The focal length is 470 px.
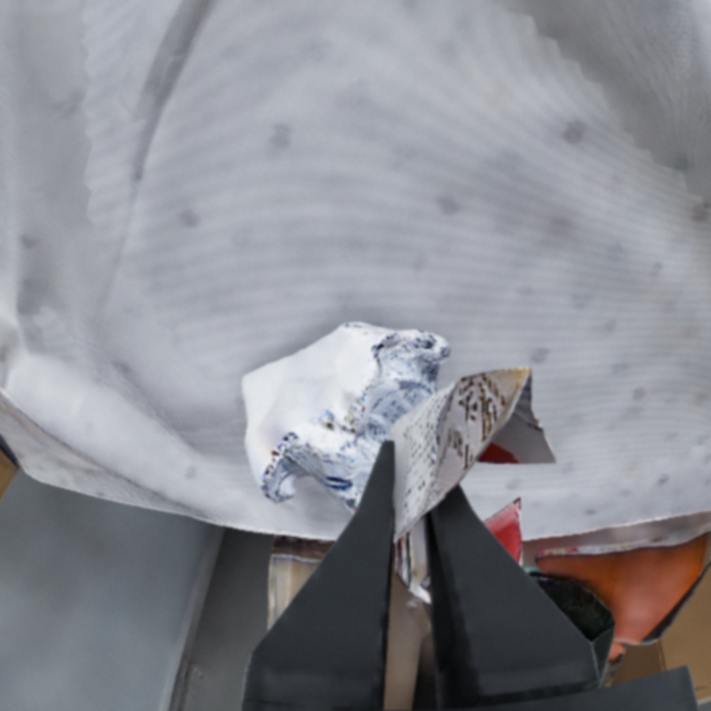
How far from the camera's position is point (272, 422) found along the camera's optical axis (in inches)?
6.32

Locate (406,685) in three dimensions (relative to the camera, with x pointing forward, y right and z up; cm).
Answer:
(47.7, 5.3, -40.8)

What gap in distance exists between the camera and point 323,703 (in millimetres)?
54

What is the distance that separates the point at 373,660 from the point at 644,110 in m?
0.150

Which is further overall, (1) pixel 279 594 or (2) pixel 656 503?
(1) pixel 279 594

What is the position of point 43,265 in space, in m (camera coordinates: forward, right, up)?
(0.170, -0.135, 0.036)

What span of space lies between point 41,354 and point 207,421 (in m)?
0.097

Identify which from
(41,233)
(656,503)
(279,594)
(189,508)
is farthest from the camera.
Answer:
(279,594)

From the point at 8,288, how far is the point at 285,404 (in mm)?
149

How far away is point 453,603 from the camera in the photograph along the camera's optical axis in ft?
0.251

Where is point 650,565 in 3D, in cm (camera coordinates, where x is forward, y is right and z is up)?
(38.9, 30.1, -22.7)

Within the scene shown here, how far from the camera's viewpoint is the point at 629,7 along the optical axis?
0.082 meters

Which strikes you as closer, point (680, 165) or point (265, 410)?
point (680, 165)

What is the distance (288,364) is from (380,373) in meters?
0.051

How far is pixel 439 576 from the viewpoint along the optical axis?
11.1 centimetres

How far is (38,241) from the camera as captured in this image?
16.1cm

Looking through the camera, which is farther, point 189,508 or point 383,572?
point 189,508

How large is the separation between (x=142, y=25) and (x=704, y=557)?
1.958 feet

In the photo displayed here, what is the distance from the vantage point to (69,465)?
0.911 feet

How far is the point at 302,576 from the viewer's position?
407 millimetres

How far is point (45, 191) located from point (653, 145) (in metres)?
0.216

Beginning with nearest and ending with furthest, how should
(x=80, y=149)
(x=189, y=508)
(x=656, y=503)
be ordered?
(x=80, y=149) → (x=656, y=503) → (x=189, y=508)

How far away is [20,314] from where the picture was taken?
0.628ft
